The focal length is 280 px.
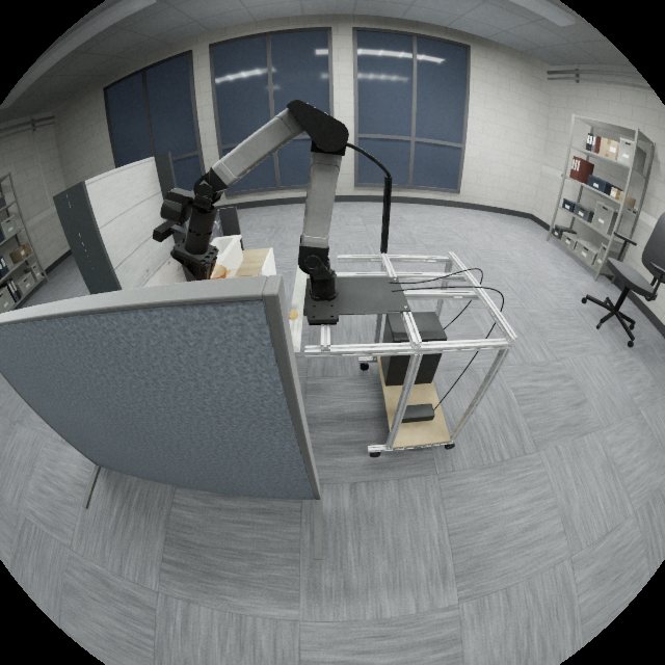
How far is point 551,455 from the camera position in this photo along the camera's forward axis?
0.860m

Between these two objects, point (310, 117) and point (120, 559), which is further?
point (120, 559)

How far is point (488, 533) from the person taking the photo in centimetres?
68.3

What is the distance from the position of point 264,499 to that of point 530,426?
1.161 metres

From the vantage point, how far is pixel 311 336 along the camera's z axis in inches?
58.43

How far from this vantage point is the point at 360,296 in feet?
2.250

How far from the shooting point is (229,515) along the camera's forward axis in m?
0.781

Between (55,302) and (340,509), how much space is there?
976 mm

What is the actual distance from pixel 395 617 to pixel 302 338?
132.6cm

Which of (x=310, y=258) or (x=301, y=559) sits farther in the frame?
(x=301, y=559)

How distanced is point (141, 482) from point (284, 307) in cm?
109.0

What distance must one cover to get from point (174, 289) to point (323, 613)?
37.47 inches

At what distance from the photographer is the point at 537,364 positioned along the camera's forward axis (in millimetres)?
1260

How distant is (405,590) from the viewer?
0.578 metres

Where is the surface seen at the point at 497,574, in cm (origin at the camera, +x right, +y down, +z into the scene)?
(55.4, 81.3, 55.9)

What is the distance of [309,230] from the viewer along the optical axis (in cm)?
53.1

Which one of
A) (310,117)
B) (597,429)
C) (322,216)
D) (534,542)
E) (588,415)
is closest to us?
(310,117)

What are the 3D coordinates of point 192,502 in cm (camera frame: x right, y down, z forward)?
(-51.8, 63.0, 80.4)

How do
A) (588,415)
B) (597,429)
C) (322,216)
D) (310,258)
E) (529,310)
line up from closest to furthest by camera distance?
(322,216), (310,258), (597,429), (588,415), (529,310)

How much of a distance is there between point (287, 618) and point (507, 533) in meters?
0.794

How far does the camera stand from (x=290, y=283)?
190.5cm

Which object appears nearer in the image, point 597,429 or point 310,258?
point 310,258

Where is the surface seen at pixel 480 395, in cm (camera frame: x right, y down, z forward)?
(43.1, 18.3, 71.6)
